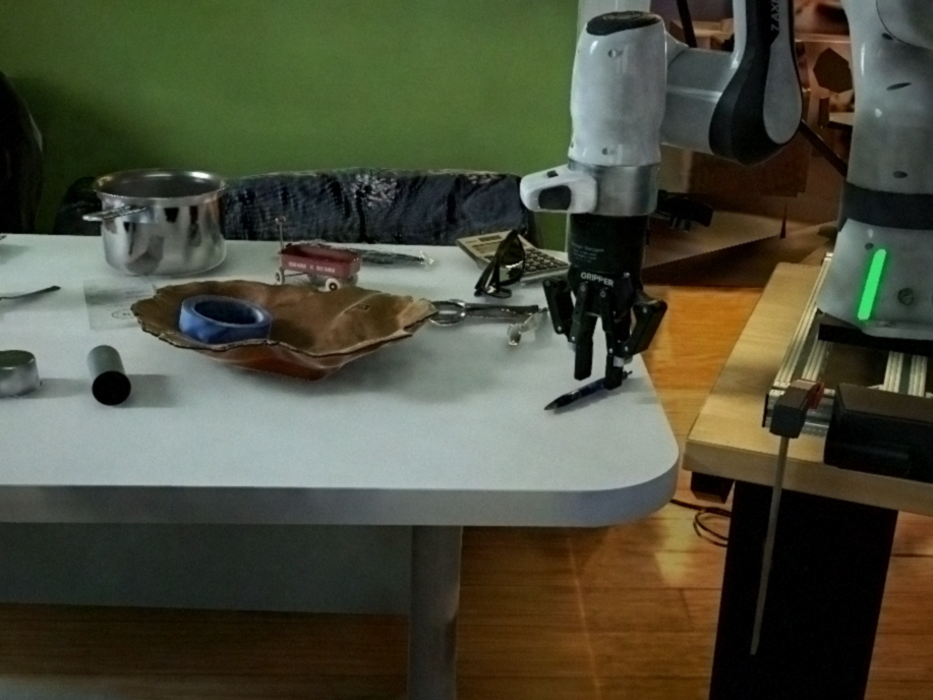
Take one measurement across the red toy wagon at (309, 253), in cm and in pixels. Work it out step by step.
Physical size ≈ 10.4 cm
Opposite edges: (280, 250), (361, 260)
Apparent size = √((361 − 280)² + (260 − 250)²) = 82 px
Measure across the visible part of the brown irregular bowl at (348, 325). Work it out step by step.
Physical size ≈ 27.2 cm
Opposite edges: (139, 322), (409, 337)
Apparent size = √((409 − 139)² + (337 − 322)²) = 270 px
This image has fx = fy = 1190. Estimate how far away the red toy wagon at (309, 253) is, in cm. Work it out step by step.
Distance = focal length × physical size ÷ apparent size = 1190 × 10.4 ÷ 82 = 150.9 cm
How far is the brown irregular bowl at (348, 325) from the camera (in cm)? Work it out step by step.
Distance = focal length × physical size ÷ apparent size = 1190 × 27.2 ÷ 270 = 119.9 cm
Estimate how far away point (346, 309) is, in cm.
130.1
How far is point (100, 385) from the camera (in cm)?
117.1
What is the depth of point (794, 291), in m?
1.503
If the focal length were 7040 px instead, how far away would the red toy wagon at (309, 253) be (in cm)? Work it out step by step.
Distance = focal length × physical size ÷ apparent size = 7040 × 10.4 ÷ 82 = 892.9 cm
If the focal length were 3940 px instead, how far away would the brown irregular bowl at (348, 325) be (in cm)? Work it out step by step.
Distance = focal length × physical size ÷ apparent size = 3940 × 27.2 ÷ 270 = 396.9 cm
